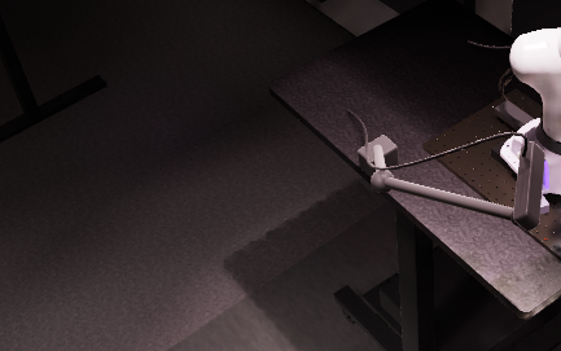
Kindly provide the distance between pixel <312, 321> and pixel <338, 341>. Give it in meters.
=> approx. 0.12 m
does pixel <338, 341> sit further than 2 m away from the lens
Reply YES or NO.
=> YES
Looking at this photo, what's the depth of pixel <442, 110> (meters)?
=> approx. 2.40 m
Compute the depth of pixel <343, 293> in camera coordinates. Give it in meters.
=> approx. 3.18 m
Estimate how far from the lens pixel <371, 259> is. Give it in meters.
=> approx. 3.43 m
